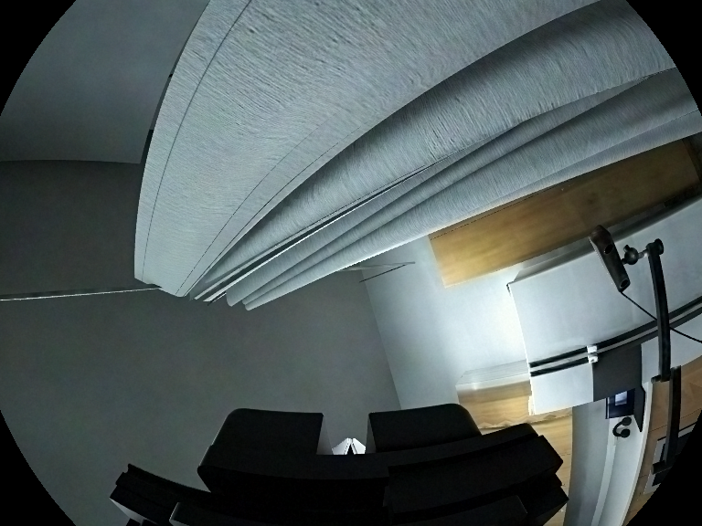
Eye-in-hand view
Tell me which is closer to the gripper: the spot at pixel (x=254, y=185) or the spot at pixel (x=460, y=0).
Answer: spot at pixel (x=460, y=0)
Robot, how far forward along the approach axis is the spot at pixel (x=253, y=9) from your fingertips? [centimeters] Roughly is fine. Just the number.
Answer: 8
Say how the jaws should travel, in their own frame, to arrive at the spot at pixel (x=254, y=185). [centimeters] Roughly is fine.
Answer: 16 left / 18 up / 33 forward
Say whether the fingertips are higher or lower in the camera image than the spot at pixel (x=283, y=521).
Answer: Higher.
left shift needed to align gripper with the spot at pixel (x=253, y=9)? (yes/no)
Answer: Yes.
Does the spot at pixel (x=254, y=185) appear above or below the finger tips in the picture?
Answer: Above.
